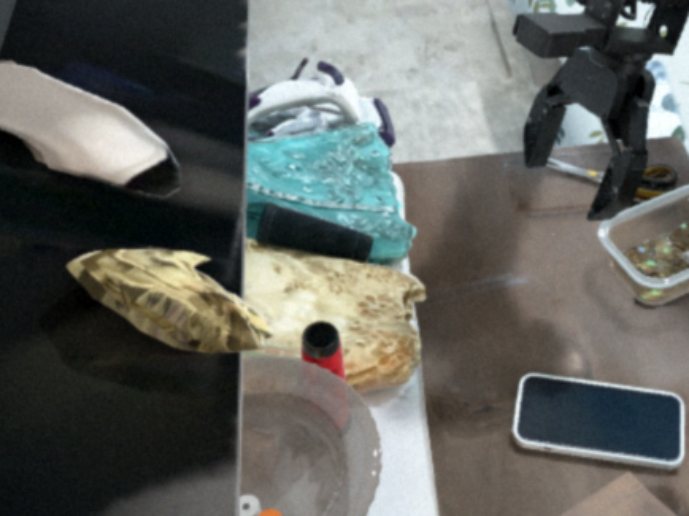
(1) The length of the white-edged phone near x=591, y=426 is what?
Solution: 16.0 cm
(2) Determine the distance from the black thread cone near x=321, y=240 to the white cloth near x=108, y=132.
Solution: 27.5 cm
